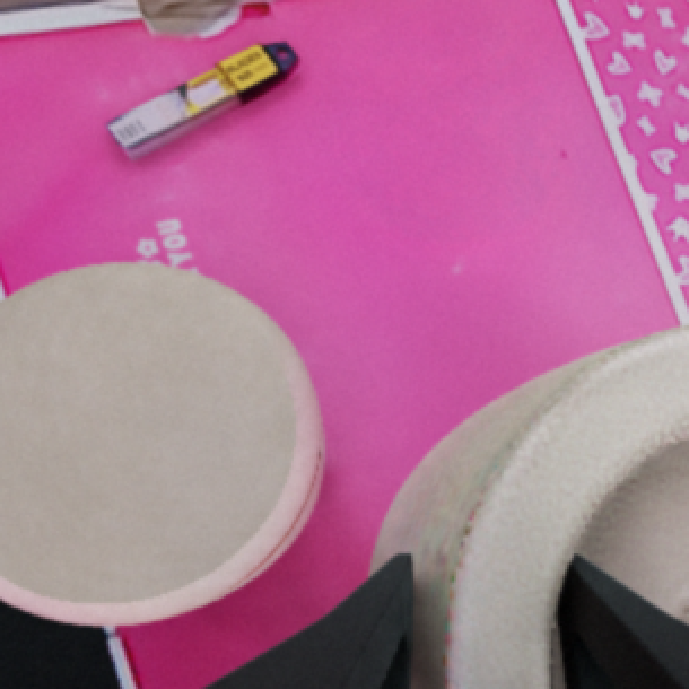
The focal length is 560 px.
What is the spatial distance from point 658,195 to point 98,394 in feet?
1.286

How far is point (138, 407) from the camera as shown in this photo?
0.231 meters

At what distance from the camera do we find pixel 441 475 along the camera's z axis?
11.6cm

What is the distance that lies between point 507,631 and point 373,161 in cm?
37.7

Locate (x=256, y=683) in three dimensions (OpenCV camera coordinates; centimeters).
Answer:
(-0.8, 3.2, 5.0)

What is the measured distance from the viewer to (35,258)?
397 millimetres

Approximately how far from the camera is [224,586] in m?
0.210

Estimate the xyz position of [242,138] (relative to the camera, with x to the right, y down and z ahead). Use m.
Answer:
(-0.055, -0.122, 0.424)

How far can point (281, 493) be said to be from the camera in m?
0.218

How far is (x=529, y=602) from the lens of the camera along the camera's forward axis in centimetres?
8.0

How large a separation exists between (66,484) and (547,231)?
33.0 cm

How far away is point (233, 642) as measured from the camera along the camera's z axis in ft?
1.039

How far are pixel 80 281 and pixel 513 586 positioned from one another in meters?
0.213

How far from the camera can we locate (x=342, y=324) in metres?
0.381
